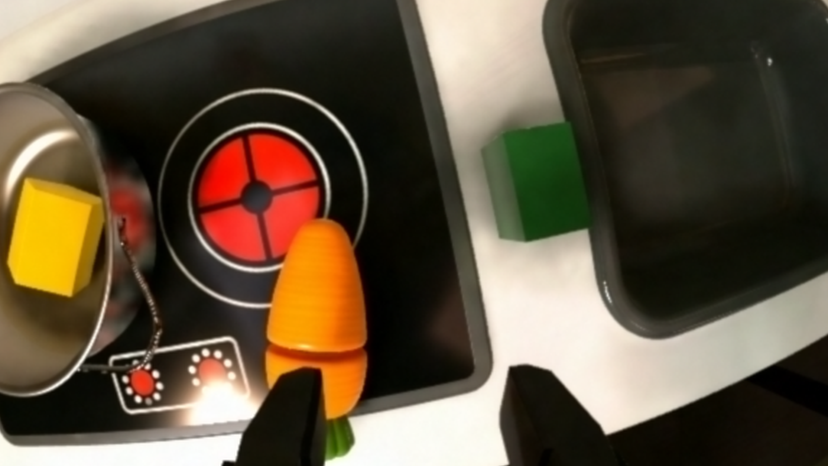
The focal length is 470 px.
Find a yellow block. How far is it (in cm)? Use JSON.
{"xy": [45, 249], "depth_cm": 15.0}
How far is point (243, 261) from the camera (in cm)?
18.6
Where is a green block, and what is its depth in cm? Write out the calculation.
Pixel: (554, 204)
Edge pixels: (524, 129), (547, 238)
Size in the image = sqrt((547 - 524)^2 + (238 - 129)^2) = 111 px
Physical size: about 3.8 cm
Depth = focal length * physical size / size in the image = 470 * 3.8 / 111 = 16.1 cm
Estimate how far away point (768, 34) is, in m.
0.225
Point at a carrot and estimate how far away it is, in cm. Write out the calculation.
Pixel: (314, 303)
Edge pixels: (317, 218), (317, 351)
Size in the image = 351 - 218 = 133 px
Physical size: about 4.6 cm
Depth = focal length * physical size / size in the image = 470 * 4.6 / 133 = 16.3 cm
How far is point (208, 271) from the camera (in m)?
0.187
